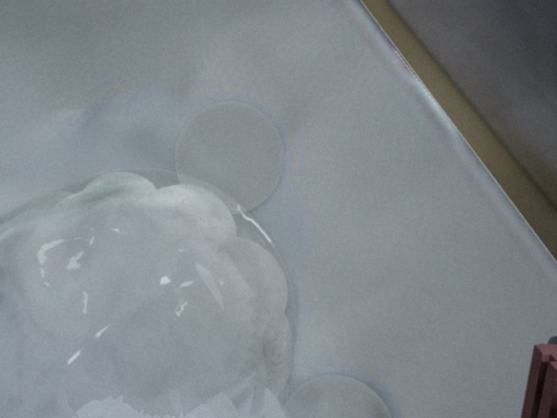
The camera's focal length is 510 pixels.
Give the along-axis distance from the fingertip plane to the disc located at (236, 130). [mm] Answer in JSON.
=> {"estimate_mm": 160}
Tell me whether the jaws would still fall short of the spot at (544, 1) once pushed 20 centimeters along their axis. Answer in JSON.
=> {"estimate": true}
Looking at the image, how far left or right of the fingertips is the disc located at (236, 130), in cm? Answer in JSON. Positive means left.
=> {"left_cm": 1.6}
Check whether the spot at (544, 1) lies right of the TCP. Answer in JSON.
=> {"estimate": true}
